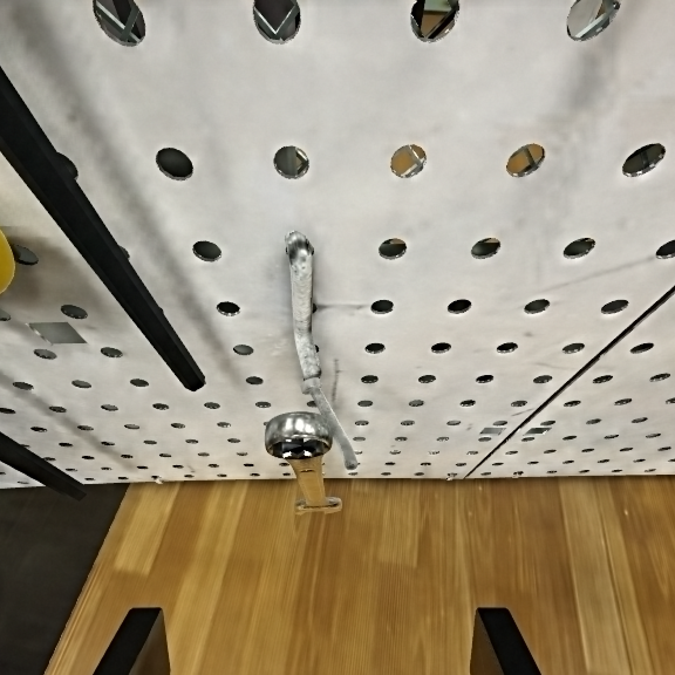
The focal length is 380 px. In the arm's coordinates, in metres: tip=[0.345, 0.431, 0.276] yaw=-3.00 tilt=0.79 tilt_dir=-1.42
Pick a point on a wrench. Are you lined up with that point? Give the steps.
Wrench: at (307, 452)
Spot straight below the gripper: (328, 595)
Offset right in the image ≈ -0.004 m
Offset up in the image ≈ 0.042 m
Image right, in the arm's axes = (cos(yaw), sin(yaw)) = (cos(-3.00), sin(-3.00)) = (-0.990, -0.141)
Image up, in the arm's axes = (-sin(yaw), cos(yaw)) = (0.141, -0.990)
Move = offset right · image right + offset up · image up = -0.004 · (-0.990, -0.141) + 0.042 · (0.141, -0.990) = (0.010, -0.041) m
Target = tip + move = (0.345, 0.431) + (0.010, -0.041) = (0.355, 0.390) m
Distance to move = √(0.010² + (-0.041)²) = 0.042 m
Lined up (within 0.02 m)? 0.042 ≥ 0.02, so no
